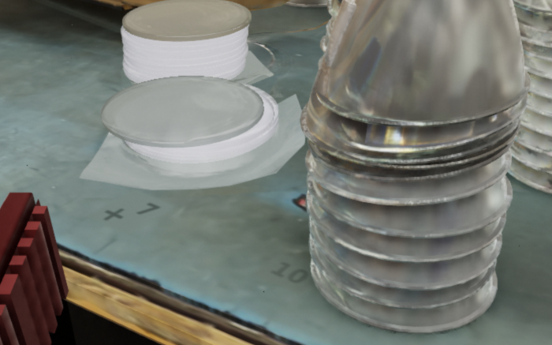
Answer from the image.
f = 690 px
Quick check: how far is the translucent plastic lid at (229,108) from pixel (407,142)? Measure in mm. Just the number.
165
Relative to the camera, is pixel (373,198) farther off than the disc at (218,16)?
no
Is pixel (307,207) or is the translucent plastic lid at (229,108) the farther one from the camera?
translucent plastic lid at (229,108)
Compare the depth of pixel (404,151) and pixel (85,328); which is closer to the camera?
pixel (404,151)
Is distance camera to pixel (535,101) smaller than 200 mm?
no
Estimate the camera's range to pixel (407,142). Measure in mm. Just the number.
219
